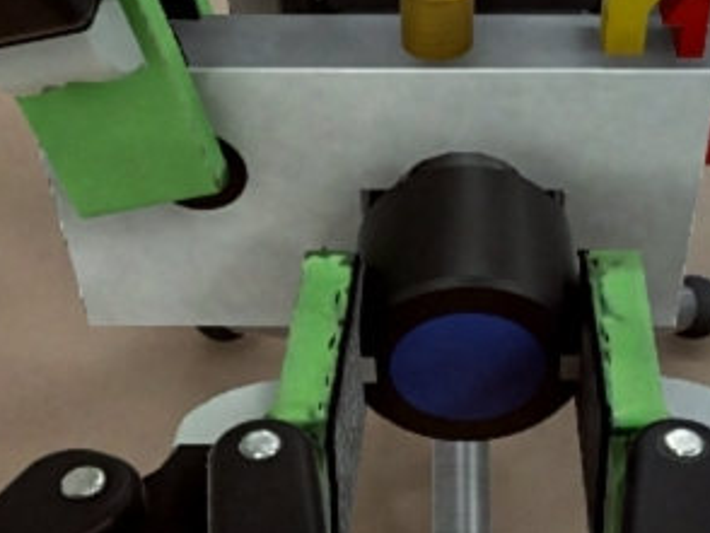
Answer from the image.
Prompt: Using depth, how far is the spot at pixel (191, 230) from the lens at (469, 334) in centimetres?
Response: The lens at (469, 334) lies at a distance from the spot at pixel (191, 230) of about 5.8 cm.

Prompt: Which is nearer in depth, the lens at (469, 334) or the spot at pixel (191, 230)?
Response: Comparing how far the lens at (469, 334) and the spot at pixel (191, 230) are from the camera, the nearer is the lens at (469, 334).

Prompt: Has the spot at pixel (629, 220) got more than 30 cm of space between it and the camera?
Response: no

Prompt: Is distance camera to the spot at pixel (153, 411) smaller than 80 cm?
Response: yes

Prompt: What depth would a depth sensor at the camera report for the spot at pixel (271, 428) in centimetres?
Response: The estimated depth of the spot at pixel (271, 428) from the camera is 13.6 cm.

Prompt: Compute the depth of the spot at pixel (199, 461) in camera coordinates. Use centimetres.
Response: From the look of it, the spot at pixel (199, 461) is 14.0 cm from the camera.

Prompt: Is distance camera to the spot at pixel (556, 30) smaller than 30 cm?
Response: yes

